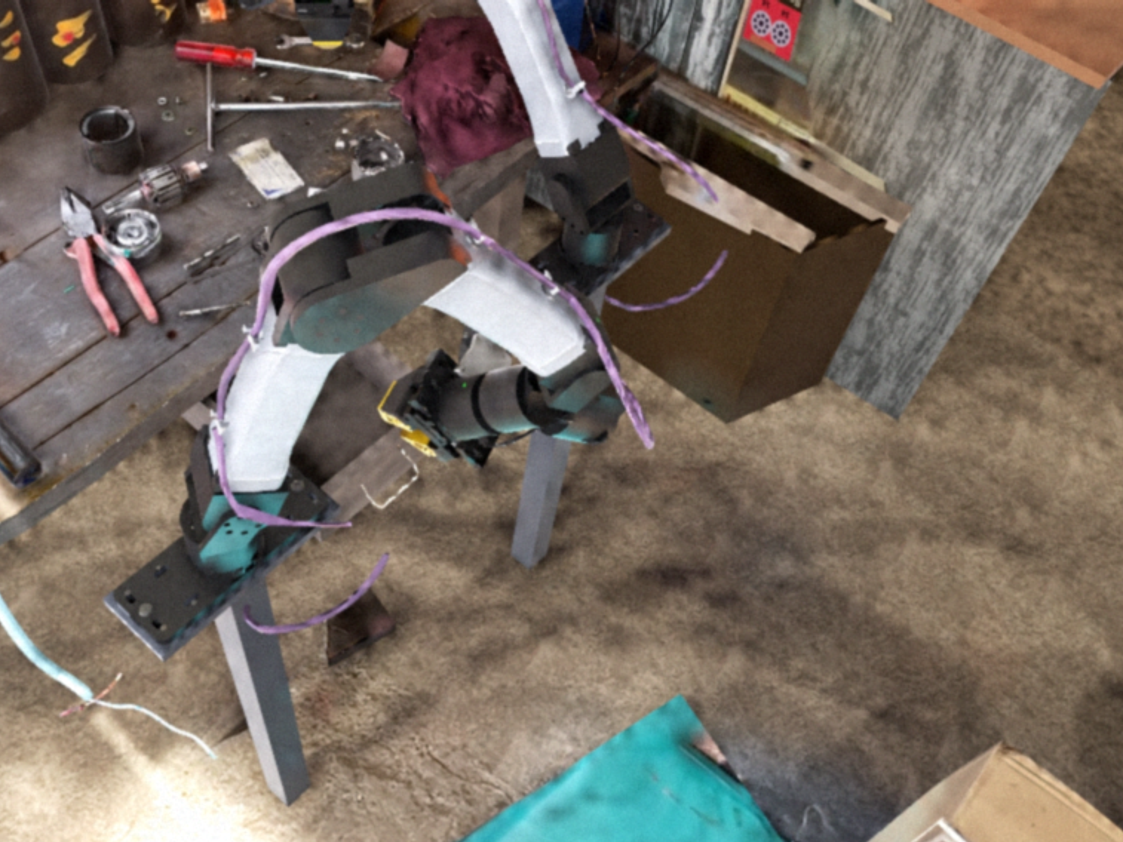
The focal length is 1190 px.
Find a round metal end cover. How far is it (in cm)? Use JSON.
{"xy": [135, 224], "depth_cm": 126.0}
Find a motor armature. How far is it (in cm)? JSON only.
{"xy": [157, 184], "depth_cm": 128.2}
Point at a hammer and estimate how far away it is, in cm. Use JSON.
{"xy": [5, 452], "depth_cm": 109.5}
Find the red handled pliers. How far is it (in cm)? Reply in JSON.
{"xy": [80, 220], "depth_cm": 127.1}
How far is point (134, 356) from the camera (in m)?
1.202
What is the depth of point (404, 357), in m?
2.151
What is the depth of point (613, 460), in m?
2.088
